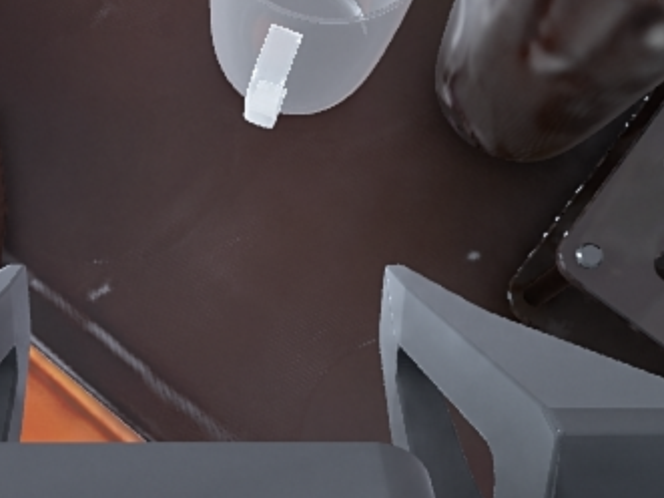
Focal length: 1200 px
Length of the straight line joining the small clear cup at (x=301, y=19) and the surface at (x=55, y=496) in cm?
About 25.9 cm, straight-line.
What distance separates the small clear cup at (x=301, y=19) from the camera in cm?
Estimated at 35.0 cm.
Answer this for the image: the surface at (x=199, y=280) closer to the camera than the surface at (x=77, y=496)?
No.
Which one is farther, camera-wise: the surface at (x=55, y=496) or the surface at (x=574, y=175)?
That would be the surface at (x=574, y=175).
